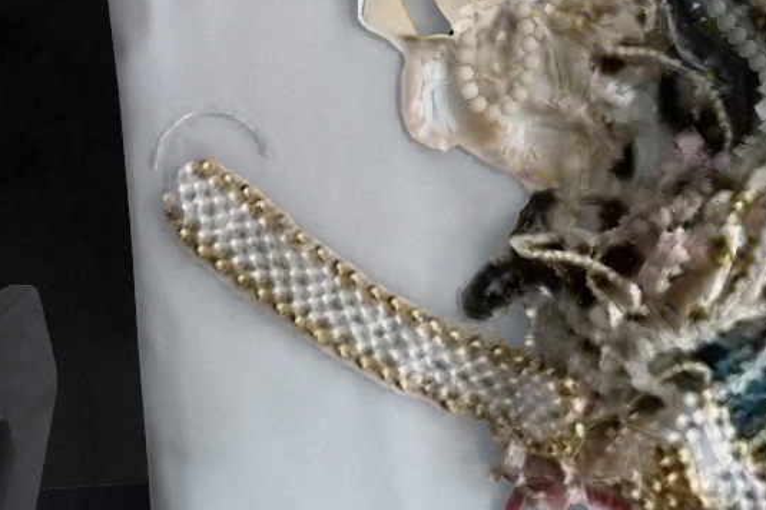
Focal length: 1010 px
The straight-line distance between the gripper tips and the white bead strand near (490, 111) is 16.0 cm.
The left/right gap between the gripper fingers and the pearl band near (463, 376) measures 1.9 cm right.
To bring the tool in line with the spot at pixel (584, 122), nudge it right.
The left/right displacement of the spot at pixel (540, 290) relative to the tool tip is 3.9 cm right.
